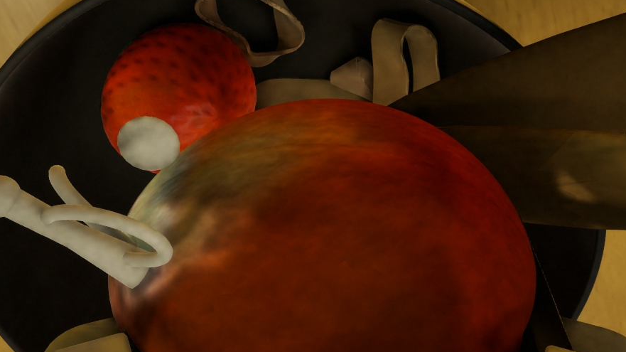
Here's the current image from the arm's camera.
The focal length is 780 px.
The range from the camera to the rounded red toy seen at (x=227, y=248) is 10.8 cm.
The distance from the rounded red toy seen at (x=227, y=248) to the point at (x=614, y=101) is 8.3 cm.
Measured from the camera, the closer of the point at (x=416, y=254) and the point at (x=33, y=72) is the point at (x=416, y=254).
In this image, the depth of the point at (x=308, y=323) is roughly 10.4 cm.
